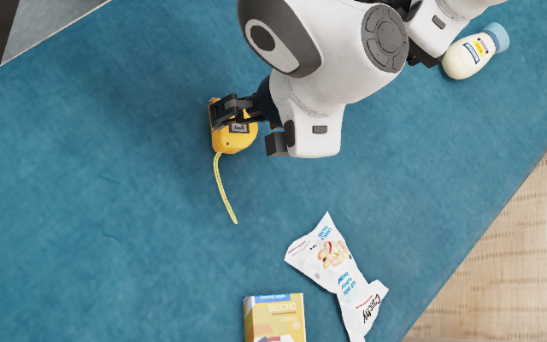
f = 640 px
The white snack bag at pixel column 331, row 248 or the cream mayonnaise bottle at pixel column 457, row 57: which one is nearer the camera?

the white snack bag

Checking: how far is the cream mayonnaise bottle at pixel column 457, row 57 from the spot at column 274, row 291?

559 mm

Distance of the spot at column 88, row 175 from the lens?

864 mm

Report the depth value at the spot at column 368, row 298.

1018 mm

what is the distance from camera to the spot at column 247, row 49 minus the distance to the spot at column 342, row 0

381 mm

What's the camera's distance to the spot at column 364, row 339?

1011 mm

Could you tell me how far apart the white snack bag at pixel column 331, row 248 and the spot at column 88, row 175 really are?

374 mm

